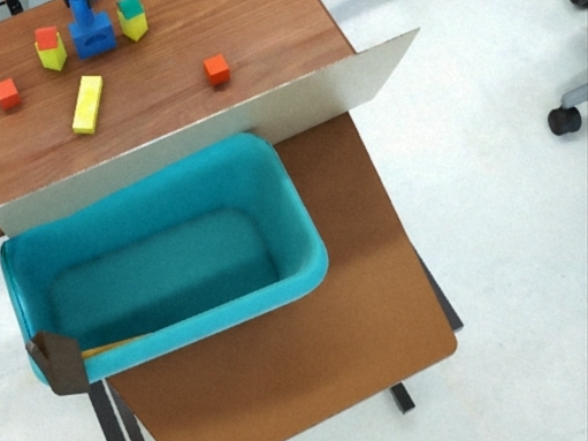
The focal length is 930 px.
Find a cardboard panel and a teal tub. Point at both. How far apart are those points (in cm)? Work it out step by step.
Cardboard panel: at (345, 80), depth ≈ 129.0 cm
Teal tub: at (173, 245), depth ≈ 139.3 cm
Gap across the image ≈ 34.6 cm
Depth gap = 139.3 − 129.0 = 10.3 cm
Distance = √(gap across the image² + depth gap²) = √(34.6² + 10.3²) = 36.1 cm
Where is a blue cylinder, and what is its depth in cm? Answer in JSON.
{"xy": [85, 20], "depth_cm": 133.7}
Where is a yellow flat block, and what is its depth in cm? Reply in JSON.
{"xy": [85, 114], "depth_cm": 134.8}
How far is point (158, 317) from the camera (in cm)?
134.4
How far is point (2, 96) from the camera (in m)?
1.355
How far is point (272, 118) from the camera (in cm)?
130.3
